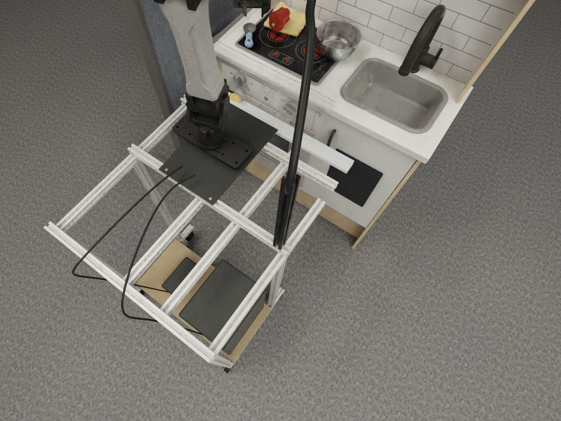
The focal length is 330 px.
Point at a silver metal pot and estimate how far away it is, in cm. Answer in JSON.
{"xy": [340, 45], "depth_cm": 93.1}
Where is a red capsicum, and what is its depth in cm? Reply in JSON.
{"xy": [274, 18], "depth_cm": 92.0}
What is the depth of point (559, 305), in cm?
126.6
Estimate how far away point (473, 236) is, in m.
1.385
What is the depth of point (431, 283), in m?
1.308
